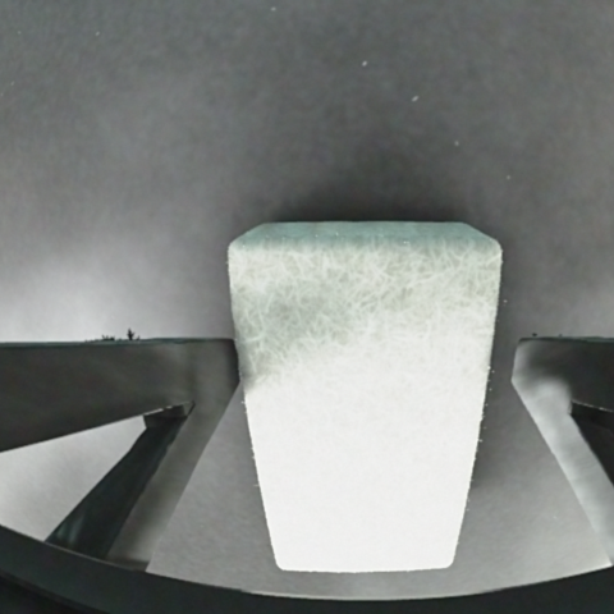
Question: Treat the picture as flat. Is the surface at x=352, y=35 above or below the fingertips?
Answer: Above.

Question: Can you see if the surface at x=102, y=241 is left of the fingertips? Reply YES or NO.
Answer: YES.

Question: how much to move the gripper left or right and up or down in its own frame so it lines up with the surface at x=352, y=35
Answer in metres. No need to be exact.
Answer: Left: 0.01 metres, up: 0.08 metres.

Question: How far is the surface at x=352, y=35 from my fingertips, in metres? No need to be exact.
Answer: Approx. 0.08 metres.

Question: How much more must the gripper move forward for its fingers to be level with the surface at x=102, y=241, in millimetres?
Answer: Approx. 23 millimetres.

